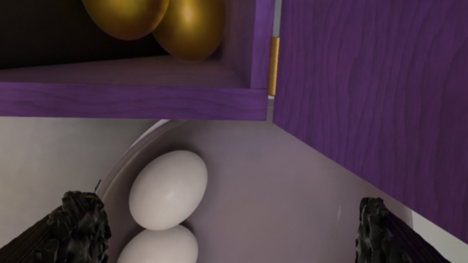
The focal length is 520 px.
Prompt: In which direction and by how much should the end effector translate sideways to align with the spot at pixel column 38, row 23? Answer in cm. A rough figure will do.
Response: left 9

Prompt: The gripper tips — how far from the white egg at column 159, row 184? Answer in cm. A rough figure will do. Number only.
Response: 23

Prompt: Do you know how far the fingertips are from the spot at pixel column 121, row 47? Answer in cm. A rough figure will do. Number only.
Response: 20

Prompt: What lateral offset separates the spot at pixel column 159, row 190 from the gripper's fingertips? Answer in cm. A rough figure will do.
Response: left 5

Prompt: Advance the TCP 8.6 cm along its approach direction: would it remain short of the spot at pixel column 159, row 190? Yes or no?
Response: Yes.

Prompt: how much further forward from the fingertips to the spot at pixel column 38, row 23
Answer in cm. A rough figure will do. Number only.
Response: 15

